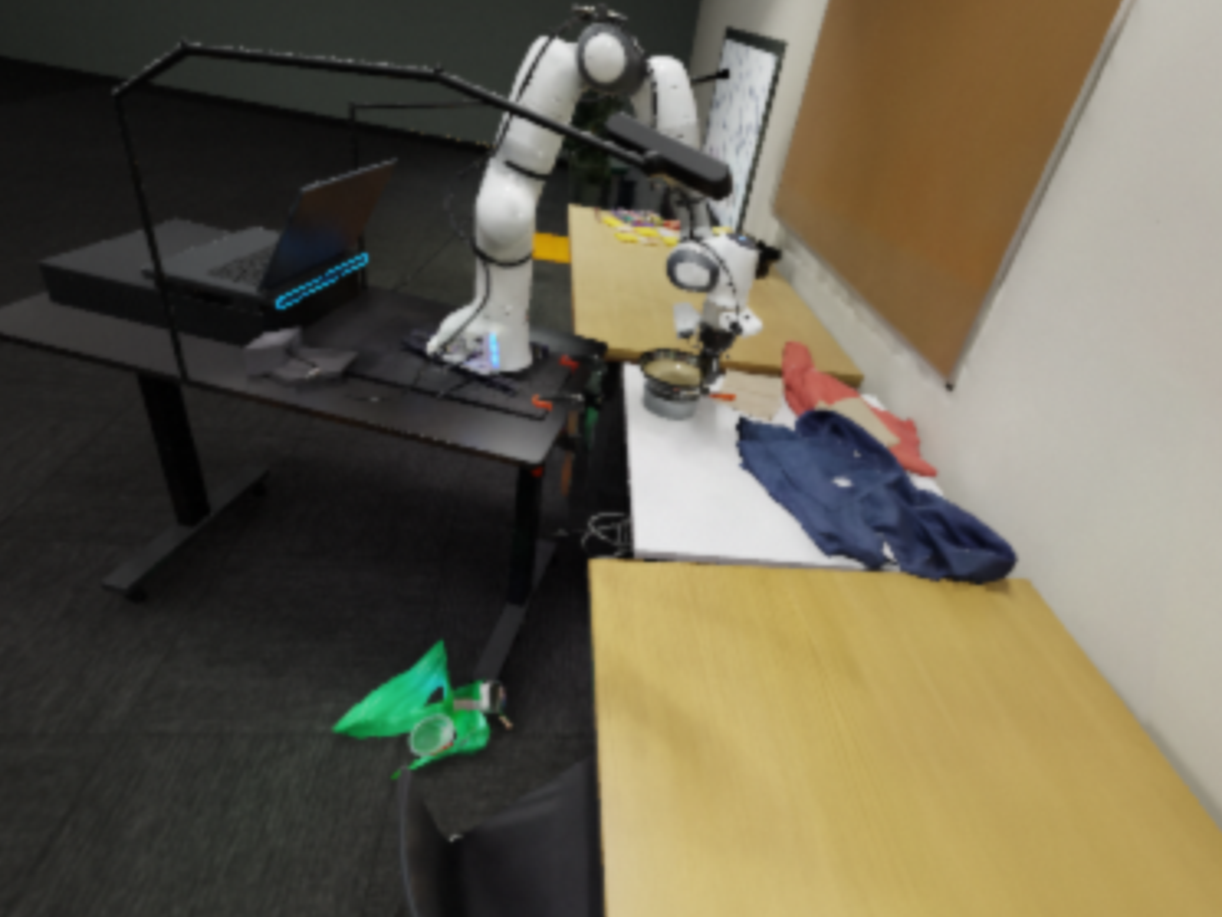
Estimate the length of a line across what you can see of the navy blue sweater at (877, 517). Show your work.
Actual size ≈ 57.7 cm
Opposite edges: (754, 420), (959, 581)
Size in pixels = sqrt((959 - 754)^2 + (581 - 420)^2) = 261 px
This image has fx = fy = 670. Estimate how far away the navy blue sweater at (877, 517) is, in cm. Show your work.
Depth = focal length * actual size / size in pixels = 670 * 57.7 / 261 = 148.1 cm
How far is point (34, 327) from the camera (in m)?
1.30
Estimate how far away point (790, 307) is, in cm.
242.4
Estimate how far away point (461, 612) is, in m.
1.92
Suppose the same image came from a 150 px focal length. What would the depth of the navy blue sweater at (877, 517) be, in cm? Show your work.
Depth = focal length * actual size / size in pixels = 150 * 57.7 / 261 = 33.2 cm
